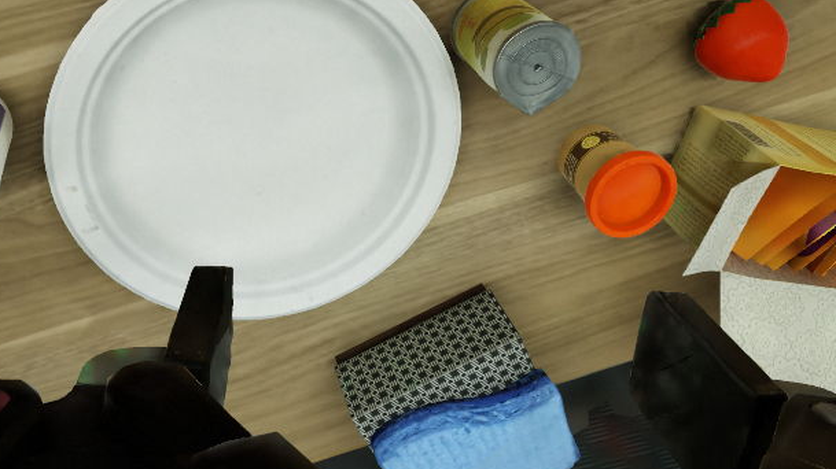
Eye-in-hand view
remaining gripper advance to the blue wavy block at (x=464, y=461) ... 275 mm
left or right from the gripper to the blue wavy block at (x=464, y=461) ... right
depth at the white plate at (x=310, y=95) ... 472 mm
required lateral move for the white plate at (x=310, y=95) ... left
tip-to-food can at (x=519, y=39) offset ... right: 78 mm / up: 6 mm / forward: 256 mm
the patterned box at (x=485, y=361) forward distance from tips along the approach axis ... 291 mm
